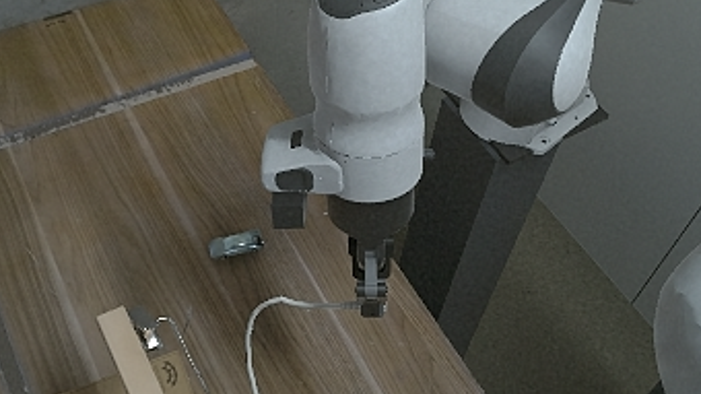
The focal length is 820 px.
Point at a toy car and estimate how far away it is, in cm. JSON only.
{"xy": [234, 248], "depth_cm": 106.1}
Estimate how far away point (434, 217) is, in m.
1.458
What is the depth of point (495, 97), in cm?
59.4
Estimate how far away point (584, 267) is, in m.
2.127
